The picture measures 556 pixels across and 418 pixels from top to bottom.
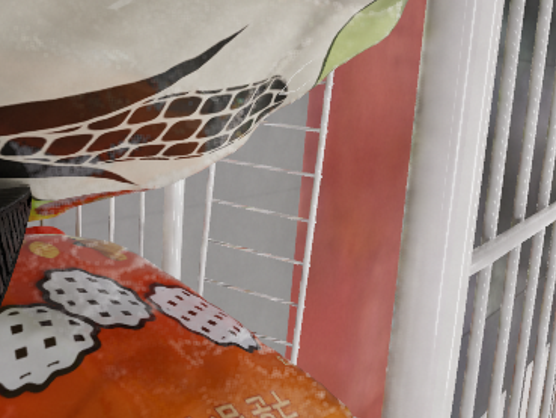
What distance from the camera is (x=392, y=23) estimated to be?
0.225 metres

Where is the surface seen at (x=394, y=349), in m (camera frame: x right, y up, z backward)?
(0.020, -0.025, -0.132)

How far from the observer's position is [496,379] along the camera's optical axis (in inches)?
7.17

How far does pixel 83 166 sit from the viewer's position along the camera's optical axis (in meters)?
0.188

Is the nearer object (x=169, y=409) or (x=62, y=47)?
(x=62, y=47)

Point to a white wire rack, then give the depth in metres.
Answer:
[457,110], 0.120 metres

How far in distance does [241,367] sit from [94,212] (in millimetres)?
1053

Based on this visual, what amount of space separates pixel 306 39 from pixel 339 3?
13 millimetres

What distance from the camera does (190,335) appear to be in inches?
11.87

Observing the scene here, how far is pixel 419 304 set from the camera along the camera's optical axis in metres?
0.127

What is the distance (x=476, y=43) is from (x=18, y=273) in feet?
0.751

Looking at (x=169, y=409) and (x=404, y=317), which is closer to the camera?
(x=404, y=317)

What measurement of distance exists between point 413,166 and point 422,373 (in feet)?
0.116

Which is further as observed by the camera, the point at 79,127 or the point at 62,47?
the point at 79,127

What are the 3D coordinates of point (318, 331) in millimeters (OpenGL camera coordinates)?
(113, -336, -2089)

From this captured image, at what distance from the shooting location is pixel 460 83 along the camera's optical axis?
119 millimetres

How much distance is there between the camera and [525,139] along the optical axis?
0.170 meters

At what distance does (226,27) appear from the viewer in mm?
160
